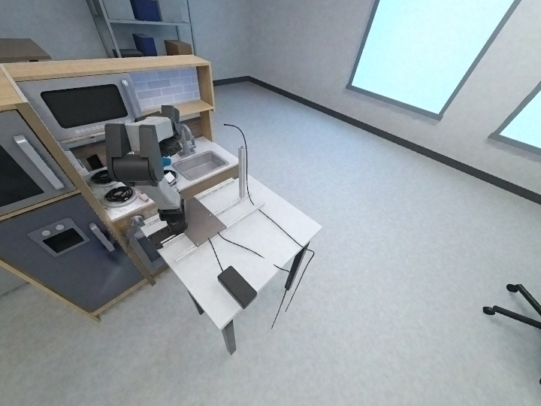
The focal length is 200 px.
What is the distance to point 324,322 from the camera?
1.188 metres

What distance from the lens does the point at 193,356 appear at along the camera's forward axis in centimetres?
103.2

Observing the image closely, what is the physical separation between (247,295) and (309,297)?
81.4 cm

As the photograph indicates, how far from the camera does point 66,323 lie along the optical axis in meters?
1.089

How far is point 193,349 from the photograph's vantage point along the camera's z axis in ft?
3.443

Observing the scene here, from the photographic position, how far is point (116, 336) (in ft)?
3.498

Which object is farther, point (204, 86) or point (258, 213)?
point (204, 86)

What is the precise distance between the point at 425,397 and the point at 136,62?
6.733ft

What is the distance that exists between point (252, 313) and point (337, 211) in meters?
1.140

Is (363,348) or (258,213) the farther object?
(363,348)

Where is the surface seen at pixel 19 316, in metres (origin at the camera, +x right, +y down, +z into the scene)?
(-1.293, 0.590, 1.095)

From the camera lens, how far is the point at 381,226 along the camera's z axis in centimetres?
177.3

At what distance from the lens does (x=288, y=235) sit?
821mm

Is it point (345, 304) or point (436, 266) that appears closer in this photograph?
point (345, 304)

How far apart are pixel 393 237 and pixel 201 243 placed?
1.622 m

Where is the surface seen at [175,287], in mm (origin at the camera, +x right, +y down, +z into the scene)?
(-577, 519, 1260)

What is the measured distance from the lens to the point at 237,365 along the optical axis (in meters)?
1.019

